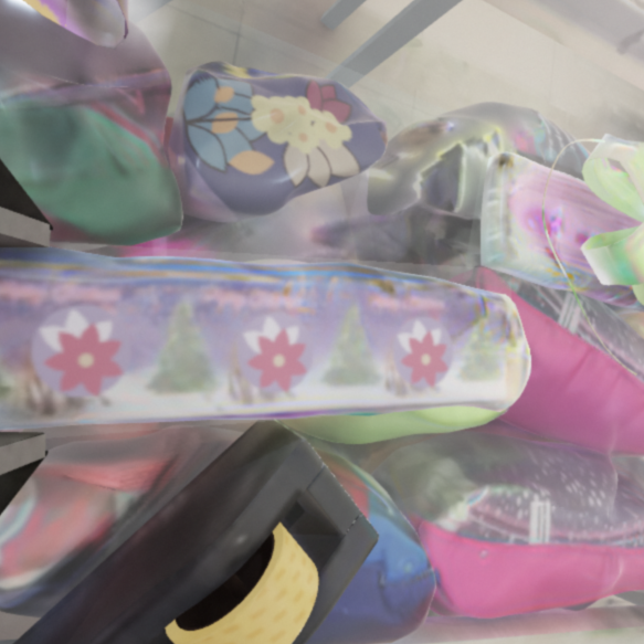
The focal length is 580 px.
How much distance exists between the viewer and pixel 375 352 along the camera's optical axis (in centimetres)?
20.2

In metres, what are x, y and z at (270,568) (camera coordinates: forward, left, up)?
(0.185, 0.017, -0.078)

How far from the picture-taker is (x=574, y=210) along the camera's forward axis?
1.031 feet

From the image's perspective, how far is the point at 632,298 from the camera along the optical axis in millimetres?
334

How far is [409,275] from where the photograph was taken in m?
0.21

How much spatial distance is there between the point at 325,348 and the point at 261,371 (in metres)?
0.02

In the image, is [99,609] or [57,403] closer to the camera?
[57,403]

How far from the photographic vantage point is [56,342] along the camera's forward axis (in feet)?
0.51

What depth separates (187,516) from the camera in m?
0.21

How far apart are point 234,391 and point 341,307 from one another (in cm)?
4.5

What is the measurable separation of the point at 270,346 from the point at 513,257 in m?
0.16

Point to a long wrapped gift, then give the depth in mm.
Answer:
(198, 322), 173 mm

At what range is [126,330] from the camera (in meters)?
0.16

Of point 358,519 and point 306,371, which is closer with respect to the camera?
point 306,371

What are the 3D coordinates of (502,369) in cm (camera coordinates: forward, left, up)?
(22.7, -7.1, -1.9)

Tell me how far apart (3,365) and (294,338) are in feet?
0.27

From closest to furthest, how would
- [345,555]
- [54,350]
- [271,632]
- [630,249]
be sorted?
[54,350], [271,632], [345,555], [630,249]

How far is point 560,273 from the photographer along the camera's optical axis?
0.31m
